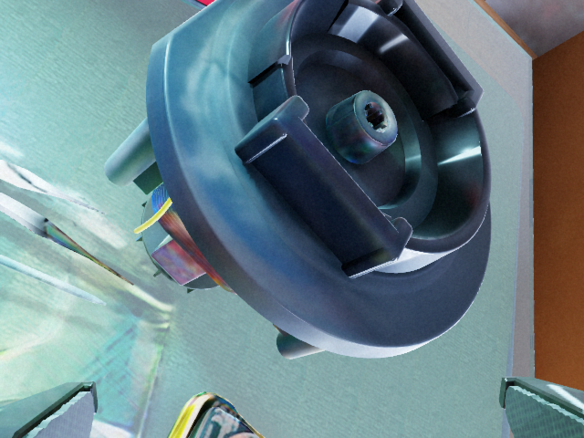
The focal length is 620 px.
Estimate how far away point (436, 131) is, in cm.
28.5
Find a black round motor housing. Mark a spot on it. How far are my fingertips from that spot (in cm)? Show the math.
Where the fingertips would meet: at (304, 396), depth ≈ 10.7 cm
Black round motor housing: at (370, 253), depth ≈ 21.1 cm
Forward = object depth - fingertip depth = 21.1 - 10.7 = 10.4 cm
Right of the fingertips ≈ 2.5 cm
Down from the fingertips ≈ -1.9 cm
Distance = sqrt(forward^2 + right^2 + down^2) = sqrt(10.4^2 + 2.5^2 + (-1.9)^2) = 10.9 cm
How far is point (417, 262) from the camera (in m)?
0.230
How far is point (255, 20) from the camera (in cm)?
23.7
